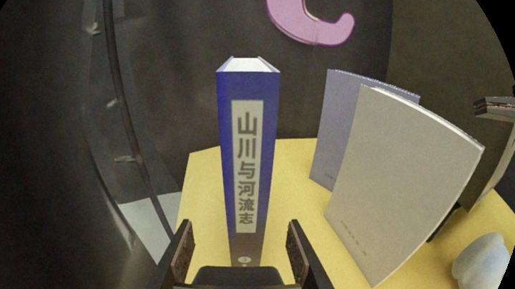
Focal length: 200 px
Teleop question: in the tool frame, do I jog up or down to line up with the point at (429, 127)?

up

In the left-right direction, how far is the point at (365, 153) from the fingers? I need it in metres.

right: 0.166

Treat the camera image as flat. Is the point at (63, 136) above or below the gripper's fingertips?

above

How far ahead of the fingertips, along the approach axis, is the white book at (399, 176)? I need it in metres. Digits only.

0.047

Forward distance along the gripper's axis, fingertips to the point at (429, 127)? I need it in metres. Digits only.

0.015

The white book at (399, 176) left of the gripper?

no

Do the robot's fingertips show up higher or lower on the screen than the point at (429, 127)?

lower

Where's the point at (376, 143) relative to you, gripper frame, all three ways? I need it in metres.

right: 0.169 / up: 0.054 / forward: 0.087

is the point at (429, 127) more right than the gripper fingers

yes

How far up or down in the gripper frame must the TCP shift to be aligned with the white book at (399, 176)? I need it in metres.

up: 0.024

